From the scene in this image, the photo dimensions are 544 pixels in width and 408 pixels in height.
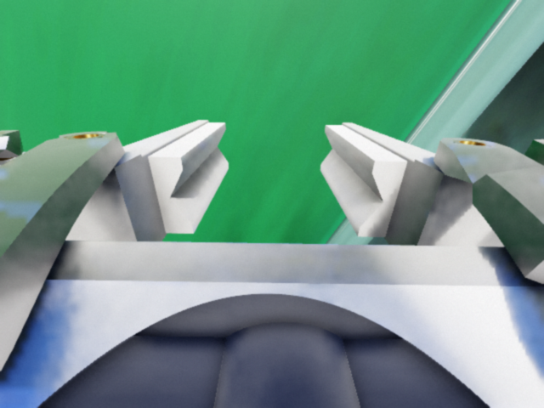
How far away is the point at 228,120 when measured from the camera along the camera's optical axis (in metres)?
0.193

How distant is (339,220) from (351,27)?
0.532ft

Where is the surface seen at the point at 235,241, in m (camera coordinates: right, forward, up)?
(-0.039, 0.250, -0.041)

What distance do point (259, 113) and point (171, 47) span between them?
79 mm

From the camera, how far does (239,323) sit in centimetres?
2.0

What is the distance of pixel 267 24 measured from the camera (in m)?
0.164

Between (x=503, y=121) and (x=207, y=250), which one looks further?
(x=503, y=121)

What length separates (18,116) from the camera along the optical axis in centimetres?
19.2

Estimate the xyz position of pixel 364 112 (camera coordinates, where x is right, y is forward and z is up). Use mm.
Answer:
(77, 190, 76)

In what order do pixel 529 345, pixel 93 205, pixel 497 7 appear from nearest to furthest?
pixel 529 345 < pixel 93 205 < pixel 497 7

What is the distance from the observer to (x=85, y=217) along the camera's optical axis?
45mm

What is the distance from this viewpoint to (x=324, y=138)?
0.656 feet

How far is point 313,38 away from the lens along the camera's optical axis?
0.167 m

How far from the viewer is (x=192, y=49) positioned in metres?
0.170

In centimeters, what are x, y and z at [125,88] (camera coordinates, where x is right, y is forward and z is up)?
(-11.7, 18.2, 9.2)

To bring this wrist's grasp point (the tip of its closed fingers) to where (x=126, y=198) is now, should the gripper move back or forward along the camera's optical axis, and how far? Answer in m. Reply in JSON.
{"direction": "back", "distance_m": 0.063}

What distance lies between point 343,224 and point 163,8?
23.0 centimetres

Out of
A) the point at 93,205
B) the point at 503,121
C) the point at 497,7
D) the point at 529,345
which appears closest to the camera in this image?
the point at 529,345

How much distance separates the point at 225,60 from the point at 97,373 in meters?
0.199

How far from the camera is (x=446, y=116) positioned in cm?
18.7

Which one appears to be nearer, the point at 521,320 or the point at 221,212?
the point at 521,320

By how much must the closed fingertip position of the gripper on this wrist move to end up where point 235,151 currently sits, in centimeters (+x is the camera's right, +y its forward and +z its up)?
(-3.4, 9.7, 2.0)

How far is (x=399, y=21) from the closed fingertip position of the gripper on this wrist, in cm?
14.7

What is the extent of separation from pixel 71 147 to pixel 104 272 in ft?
0.091

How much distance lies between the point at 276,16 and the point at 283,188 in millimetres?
132

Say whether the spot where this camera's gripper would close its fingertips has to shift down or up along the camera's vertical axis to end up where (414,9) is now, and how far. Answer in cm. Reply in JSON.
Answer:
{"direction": "up", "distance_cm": 10.9}

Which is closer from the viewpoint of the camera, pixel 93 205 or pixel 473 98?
pixel 93 205
